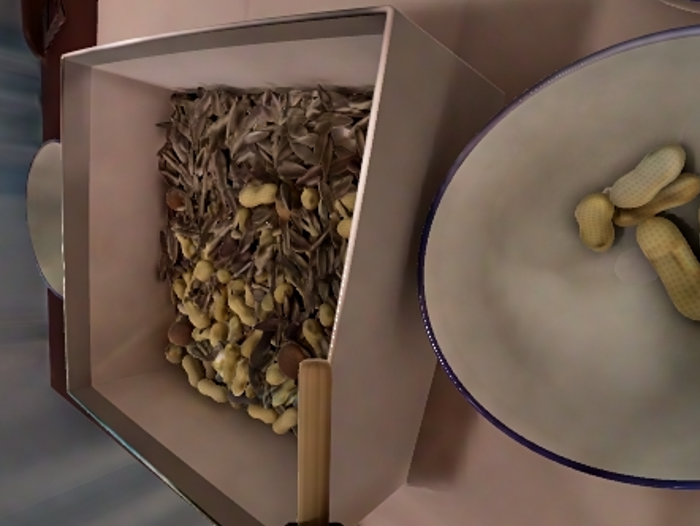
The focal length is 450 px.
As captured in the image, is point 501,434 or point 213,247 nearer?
point 501,434

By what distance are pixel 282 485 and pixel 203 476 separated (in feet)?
0.154

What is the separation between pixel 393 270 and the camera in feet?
0.625

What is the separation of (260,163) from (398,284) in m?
0.140

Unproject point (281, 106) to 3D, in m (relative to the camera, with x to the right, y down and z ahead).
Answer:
(-0.044, -0.088, 0.277)

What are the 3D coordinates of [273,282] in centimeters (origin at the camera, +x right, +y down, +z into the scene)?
(-5.3, 1.5, 29.0)

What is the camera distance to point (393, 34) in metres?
0.154

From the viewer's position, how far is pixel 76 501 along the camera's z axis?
68.0 cm

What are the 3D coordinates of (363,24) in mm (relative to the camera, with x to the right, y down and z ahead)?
(2, -77, 165)

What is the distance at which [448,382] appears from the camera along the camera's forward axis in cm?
26.2

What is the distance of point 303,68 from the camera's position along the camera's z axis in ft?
0.774

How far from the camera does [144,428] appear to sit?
274 millimetres

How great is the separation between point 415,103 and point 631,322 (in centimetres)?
13.0

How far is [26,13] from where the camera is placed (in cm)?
48.8

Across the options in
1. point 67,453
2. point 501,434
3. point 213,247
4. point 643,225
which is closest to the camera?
point 643,225

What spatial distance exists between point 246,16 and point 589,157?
0.248 m

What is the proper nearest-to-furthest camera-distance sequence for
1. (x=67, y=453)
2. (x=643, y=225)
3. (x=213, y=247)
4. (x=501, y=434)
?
(x=643, y=225) → (x=501, y=434) → (x=213, y=247) → (x=67, y=453)

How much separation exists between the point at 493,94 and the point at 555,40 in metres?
0.033

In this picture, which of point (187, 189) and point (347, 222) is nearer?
point (347, 222)

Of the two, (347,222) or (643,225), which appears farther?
(347,222)

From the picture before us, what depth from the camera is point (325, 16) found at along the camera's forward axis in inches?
6.46

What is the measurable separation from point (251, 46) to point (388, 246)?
0.358 ft

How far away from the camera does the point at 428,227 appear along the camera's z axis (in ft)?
0.624
